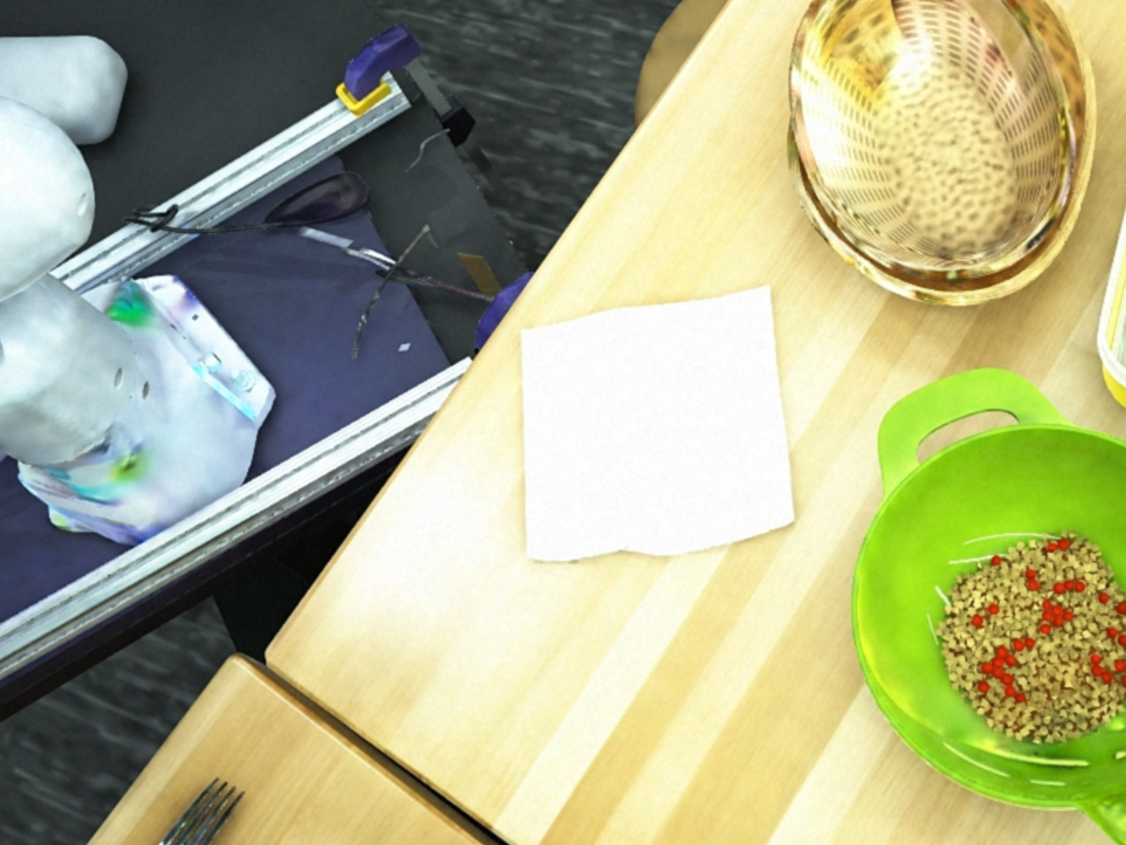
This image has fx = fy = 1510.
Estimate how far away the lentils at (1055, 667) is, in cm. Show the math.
Physical size: about 10.1 cm
Edge pixels: (1003, 558), (1088, 736)
Apparent size = sqrt((1088 - 1003)^2 + (736 - 558)^2) = 197 px
Distance = focal length * physical size / apparent size = 1510 * 10.1 / 197 = 77.4 cm
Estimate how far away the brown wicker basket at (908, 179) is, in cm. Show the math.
Physical size: about 15.2 cm
Edge pixels: (803, 163), (1055, 63)
Apparent size = sqrt((1055 - 803)^2 + (163 - 63)^2) = 271 px
Distance = focal length * physical size / apparent size = 1510 * 15.2 / 271 = 84.7 cm
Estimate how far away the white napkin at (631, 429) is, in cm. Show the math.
Physical size: about 15.6 cm
Edge pixels: (524, 441), (782, 413)
Apparent size = sqrt((782 - 524)^2 + (441 - 413)^2) = 260 px
Distance = focal length * physical size / apparent size = 1510 * 15.6 / 260 = 90.6 cm
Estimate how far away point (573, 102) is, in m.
2.185
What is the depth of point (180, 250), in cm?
121.5
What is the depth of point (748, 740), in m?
0.809
